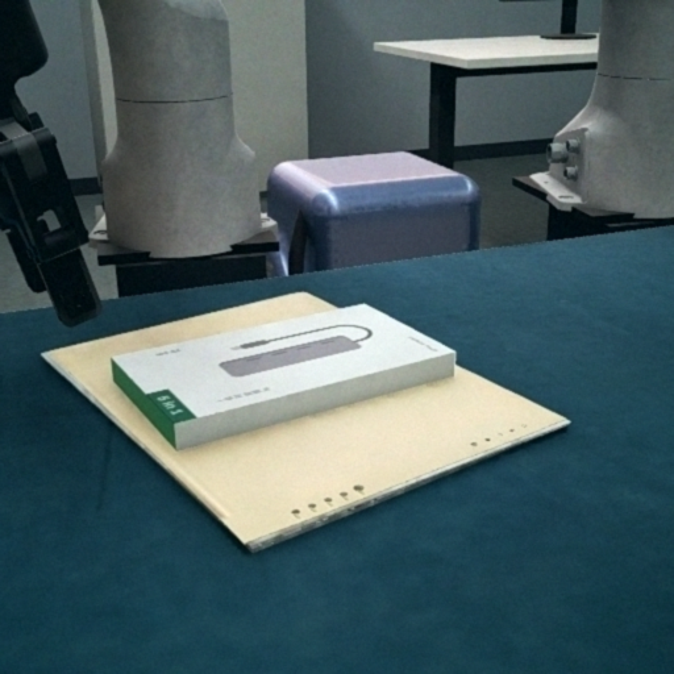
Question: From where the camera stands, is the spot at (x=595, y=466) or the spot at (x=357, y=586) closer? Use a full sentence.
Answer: Between the spot at (x=357, y=586) and the spot at (x=595, y=466), the nearer to the camera turns out to be the spot at (x=357, y=586).

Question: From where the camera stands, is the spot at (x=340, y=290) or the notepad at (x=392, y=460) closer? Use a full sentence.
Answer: Between the notepad at (x=392, y=460) and the spot at (x=340, y=290), the nearer to the camera turns out to be the notepad at (x=392, y=460).

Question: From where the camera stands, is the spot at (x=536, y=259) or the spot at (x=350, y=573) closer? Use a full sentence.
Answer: Between the spot at (x=350, y=573) and the spot at (x=536, y=259), the nearer to the camera turns out to be the spot at (x=350, y=573).

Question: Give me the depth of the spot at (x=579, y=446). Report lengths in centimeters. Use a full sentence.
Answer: The camera is separated from the spot at (x=579, y=446) by 53.2 cm.

